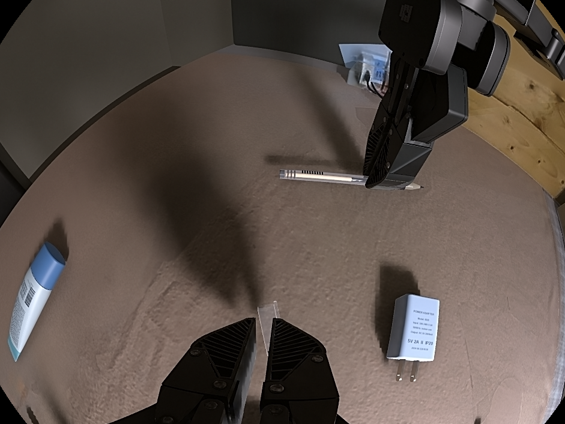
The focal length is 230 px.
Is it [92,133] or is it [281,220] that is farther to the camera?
[92,133]

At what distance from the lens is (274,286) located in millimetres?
169

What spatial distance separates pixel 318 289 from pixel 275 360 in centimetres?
9.5

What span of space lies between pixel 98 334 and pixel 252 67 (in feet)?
1.605

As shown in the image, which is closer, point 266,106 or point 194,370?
point 194,370

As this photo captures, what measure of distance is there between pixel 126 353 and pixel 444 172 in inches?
15.61

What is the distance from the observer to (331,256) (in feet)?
0.603

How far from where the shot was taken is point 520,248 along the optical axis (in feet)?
0.611

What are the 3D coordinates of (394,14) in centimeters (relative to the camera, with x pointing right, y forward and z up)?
(6.9, 9.4, 12.4)

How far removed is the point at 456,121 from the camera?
9.3cm

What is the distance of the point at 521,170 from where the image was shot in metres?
0.283

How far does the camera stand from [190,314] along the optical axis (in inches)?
6.01

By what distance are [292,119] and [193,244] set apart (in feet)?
0.669

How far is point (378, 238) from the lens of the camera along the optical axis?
194mm

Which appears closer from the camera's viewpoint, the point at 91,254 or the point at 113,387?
the point at 113,387

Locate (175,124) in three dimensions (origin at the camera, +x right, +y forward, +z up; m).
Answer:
(-0.151, 0.284, 0.125)

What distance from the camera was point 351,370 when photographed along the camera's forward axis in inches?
5.21

